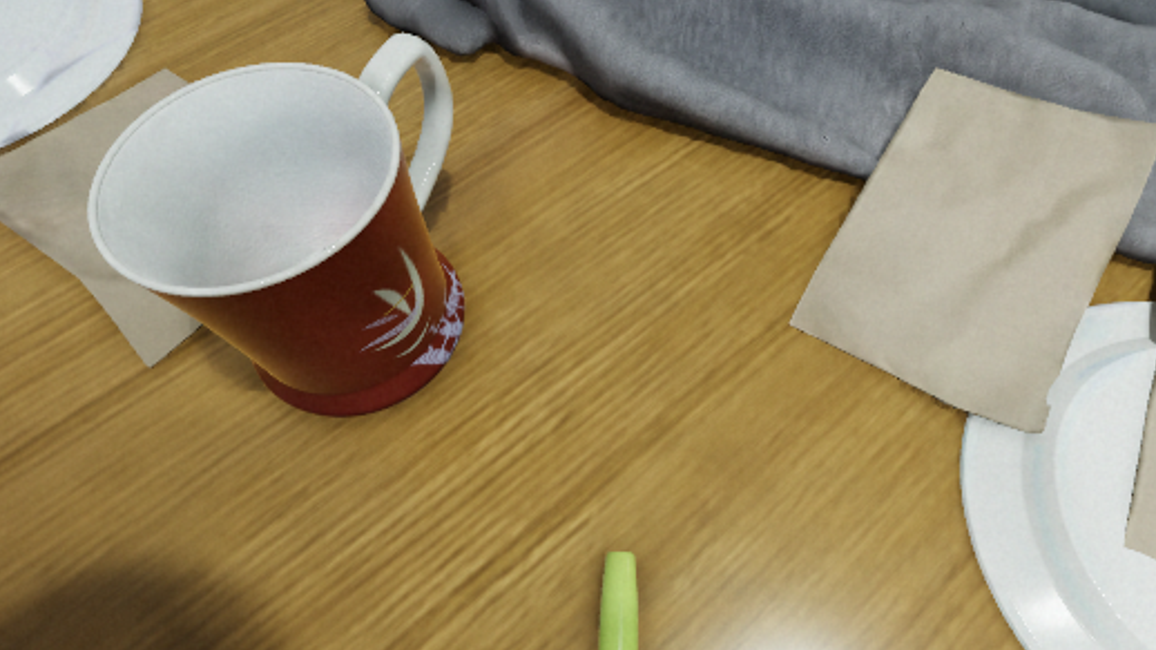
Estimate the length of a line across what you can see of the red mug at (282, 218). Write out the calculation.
Real size ≈ 12.7 cm
Edges: (250, 65), (325, 417)
Size in the image = √((325 − 250)² + (417 − 65)²) = 360 px
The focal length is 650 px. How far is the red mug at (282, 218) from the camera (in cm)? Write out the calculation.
Distance from the camera = focal length × real size / size in the image = 650 × 12.7 / 360 = 22.9 cm
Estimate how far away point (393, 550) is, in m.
0.237
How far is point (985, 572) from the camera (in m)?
0.230
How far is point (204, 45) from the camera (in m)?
0.356
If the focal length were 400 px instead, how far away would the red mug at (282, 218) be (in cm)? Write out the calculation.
Distance from the camera = focal length × real size / size in the image = 400 × 12.7 / 360 = 14.1 cm
